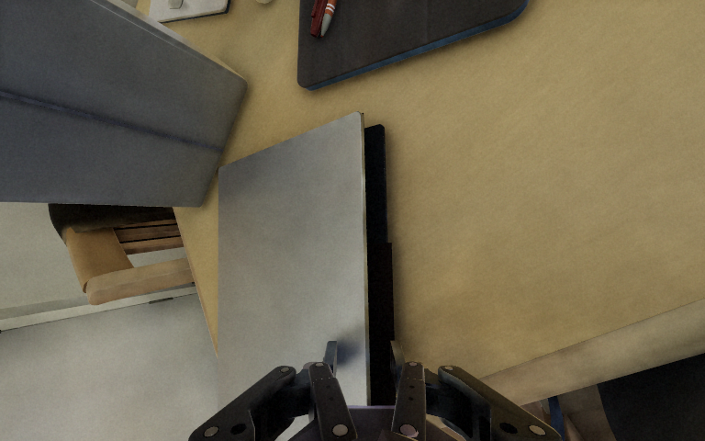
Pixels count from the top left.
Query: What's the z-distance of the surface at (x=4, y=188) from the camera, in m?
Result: Its depth is about 0.231 m.
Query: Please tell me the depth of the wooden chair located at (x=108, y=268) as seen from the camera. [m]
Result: 0.389 m, roughly.
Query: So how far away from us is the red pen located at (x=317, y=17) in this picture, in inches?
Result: Maybe 9.3 in.
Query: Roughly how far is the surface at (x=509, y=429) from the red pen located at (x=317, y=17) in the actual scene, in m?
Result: Approximately 0.309 m.
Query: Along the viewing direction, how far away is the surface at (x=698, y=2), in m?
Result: I'd say 0.125 m.
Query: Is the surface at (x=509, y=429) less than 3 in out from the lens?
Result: no
